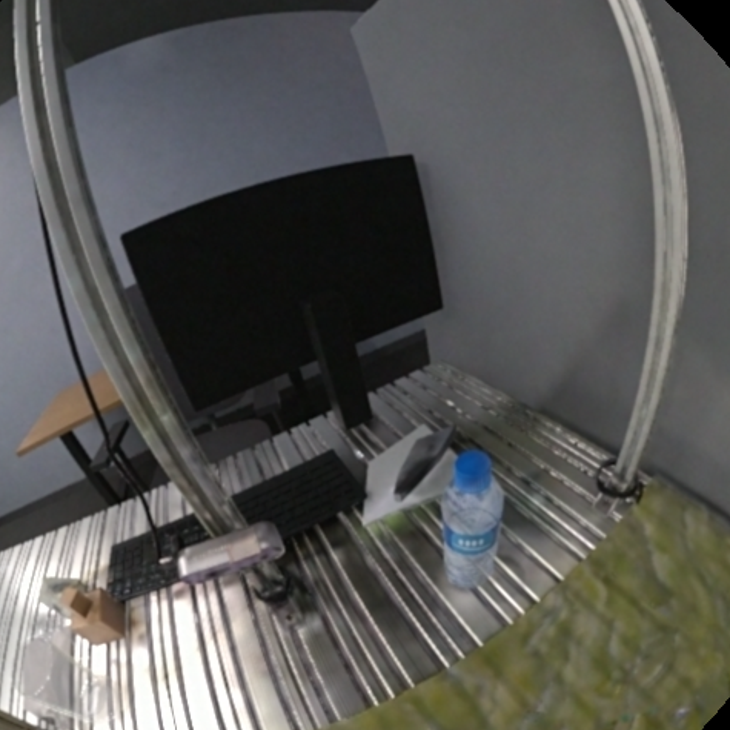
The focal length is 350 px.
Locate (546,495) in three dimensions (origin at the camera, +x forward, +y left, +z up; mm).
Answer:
(422, -259, -178)

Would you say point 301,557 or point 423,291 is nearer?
point 301,557

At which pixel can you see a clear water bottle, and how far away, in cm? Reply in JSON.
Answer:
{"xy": [475, 566], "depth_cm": 29.4}

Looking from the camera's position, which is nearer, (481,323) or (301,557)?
(301,557)

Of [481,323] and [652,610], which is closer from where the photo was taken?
[652,610]

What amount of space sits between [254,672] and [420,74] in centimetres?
92.3

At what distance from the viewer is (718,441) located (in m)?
0.278

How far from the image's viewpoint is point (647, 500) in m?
0.342

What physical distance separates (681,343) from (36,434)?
202.8 cm

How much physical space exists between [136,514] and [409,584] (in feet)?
1.716

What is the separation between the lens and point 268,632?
0.311 metres

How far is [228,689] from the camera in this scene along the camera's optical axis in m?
0.242

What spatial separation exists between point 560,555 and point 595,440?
0.249 metres

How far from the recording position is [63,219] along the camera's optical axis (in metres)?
0.149

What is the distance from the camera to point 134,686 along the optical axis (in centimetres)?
22.5

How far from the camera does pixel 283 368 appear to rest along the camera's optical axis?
605mm

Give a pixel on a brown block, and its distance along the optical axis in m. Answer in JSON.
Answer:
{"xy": [100, 607], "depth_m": 0.282}

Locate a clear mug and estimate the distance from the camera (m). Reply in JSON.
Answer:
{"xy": [100, 698], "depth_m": 0.175}

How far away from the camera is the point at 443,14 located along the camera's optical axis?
35.4 cm

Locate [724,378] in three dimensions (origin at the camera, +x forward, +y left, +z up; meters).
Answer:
(0.260, -0.434, -0.008)
